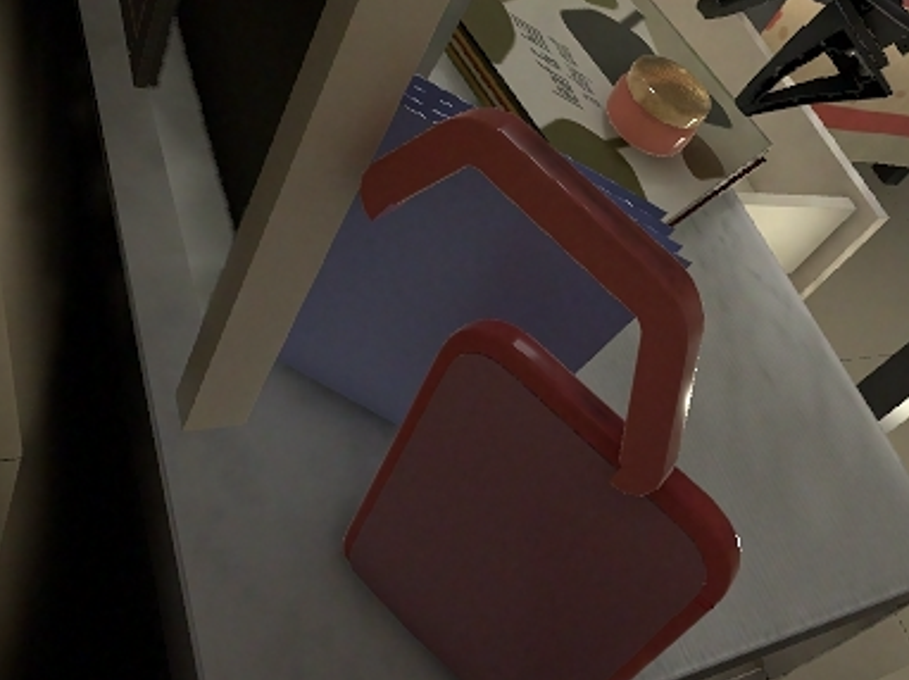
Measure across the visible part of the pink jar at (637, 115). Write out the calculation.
Physical span: about 5.6 cm
Edges: (609, 93), (680, 149)
Span in the image = sqrt((680 - 609)^2 + (149 - 93)^2) = 90 px
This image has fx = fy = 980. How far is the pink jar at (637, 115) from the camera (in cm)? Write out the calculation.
Depth = focal length * physical span / span in the image = 980 * 5.6 / 90 = 61.0 cm
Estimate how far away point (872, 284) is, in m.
2.125
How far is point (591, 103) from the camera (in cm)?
61.1
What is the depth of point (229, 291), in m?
0.322
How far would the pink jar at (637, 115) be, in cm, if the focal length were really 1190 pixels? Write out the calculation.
Depth = focal length * physical span / span in the image = 1190 * 5.6 / 90 = 74.0 cm
